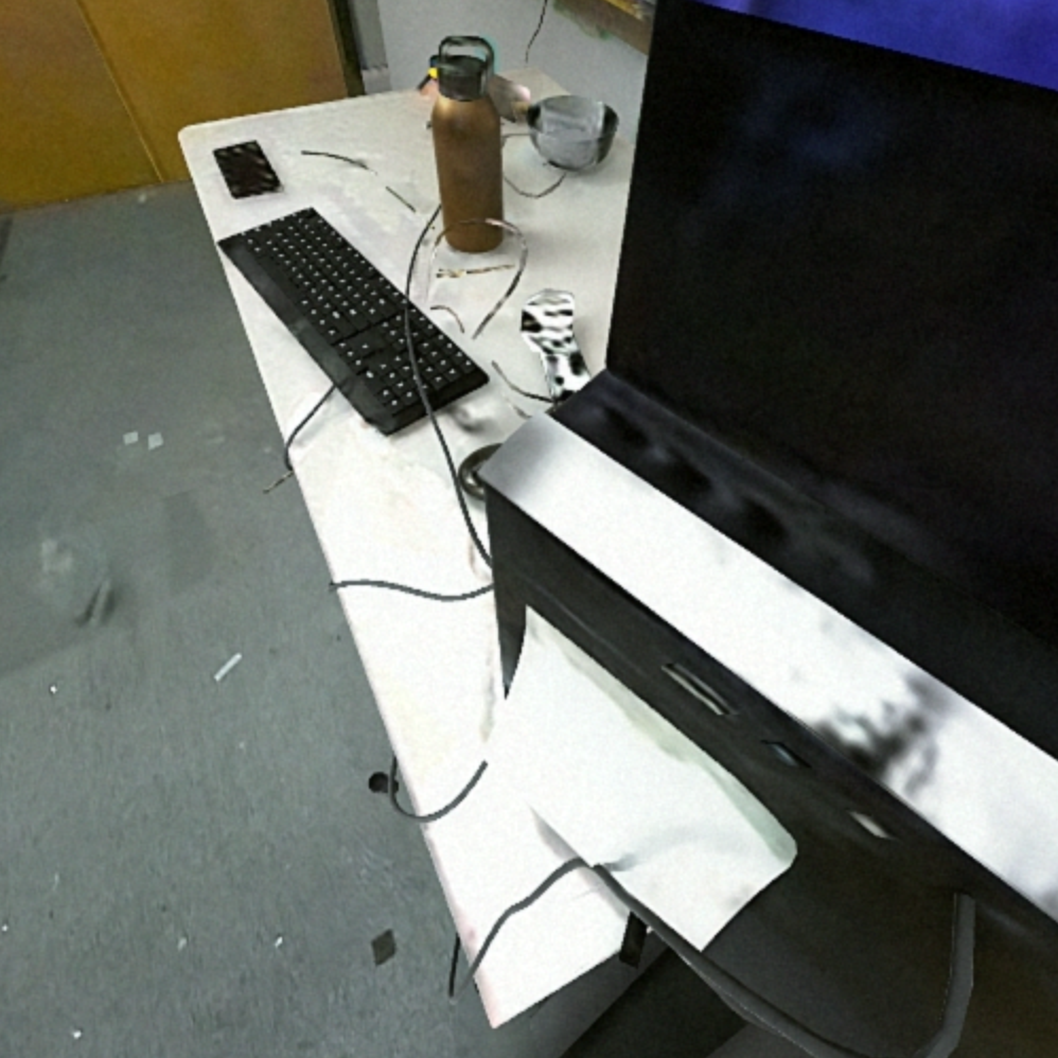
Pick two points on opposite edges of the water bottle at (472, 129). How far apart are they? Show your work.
Physical size ~ 8.4 cm
Edge pixels: (432, 134), (499, 127)
Apparent size = sqrt((499 - 432)**2 + (134 - 127)**2) = 67 px
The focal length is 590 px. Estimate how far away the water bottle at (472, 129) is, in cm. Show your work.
Depth = focal length * physical size / apparent size = 590 * 8.4 / 67 = 74.0 cm
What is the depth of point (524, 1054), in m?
0.860
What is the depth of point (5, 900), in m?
0.931
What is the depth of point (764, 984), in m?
0.238
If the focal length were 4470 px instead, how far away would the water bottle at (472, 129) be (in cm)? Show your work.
Depth = focal length * physical size / apparent size = 4470 * 8.4 / 67 = 560.4 cm
